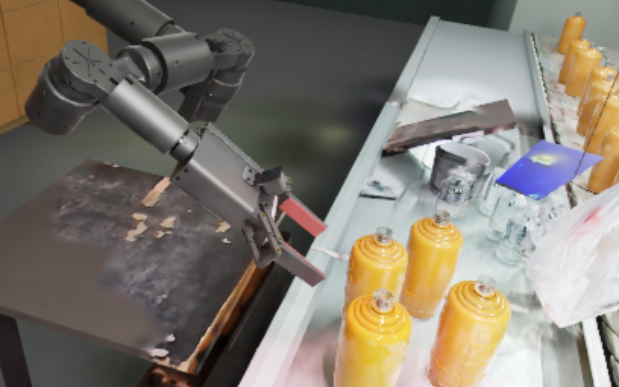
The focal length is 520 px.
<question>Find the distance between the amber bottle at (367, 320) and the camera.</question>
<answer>0.638 m.</answer>
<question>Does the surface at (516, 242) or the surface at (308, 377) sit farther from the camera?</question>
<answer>The surface at (516, 242).</answer>
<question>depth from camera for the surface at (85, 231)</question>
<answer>1.269 m.</answer>
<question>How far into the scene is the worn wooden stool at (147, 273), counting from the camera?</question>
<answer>1.166 m.</answer>
